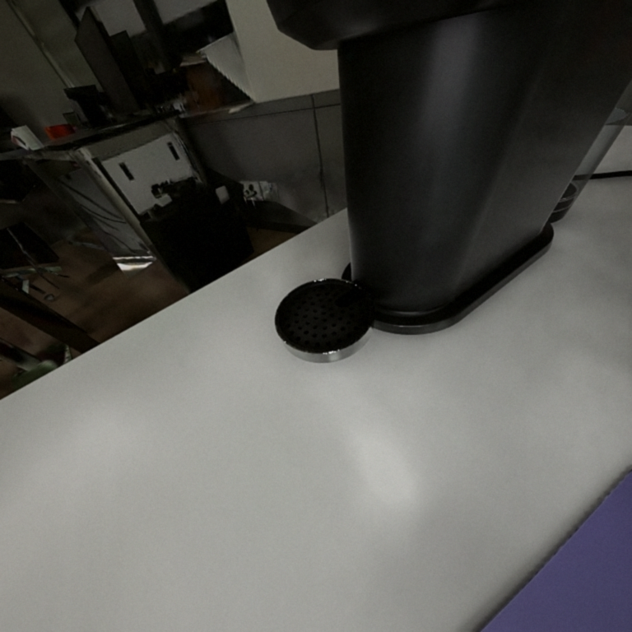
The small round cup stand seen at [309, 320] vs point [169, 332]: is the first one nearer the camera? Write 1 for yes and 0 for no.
1
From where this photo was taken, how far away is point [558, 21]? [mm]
Estimated at 95 millimetres.
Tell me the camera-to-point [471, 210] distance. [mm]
About 146 millimetres from the camera.
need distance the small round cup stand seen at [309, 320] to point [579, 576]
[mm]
The distance is about 204 millimetres.
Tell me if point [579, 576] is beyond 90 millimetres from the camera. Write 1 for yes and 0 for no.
1
